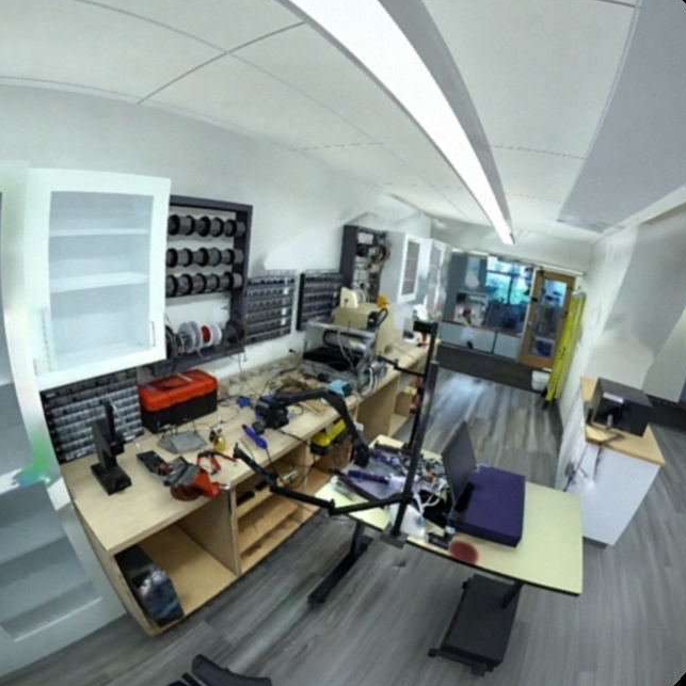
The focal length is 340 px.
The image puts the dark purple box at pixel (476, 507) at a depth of 1.20 metres.
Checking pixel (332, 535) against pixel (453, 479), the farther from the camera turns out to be pixel (332, 535).
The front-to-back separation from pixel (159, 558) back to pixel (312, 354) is 1.05 metres.
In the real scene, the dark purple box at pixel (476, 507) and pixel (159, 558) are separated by 1.78 metres, point to point.
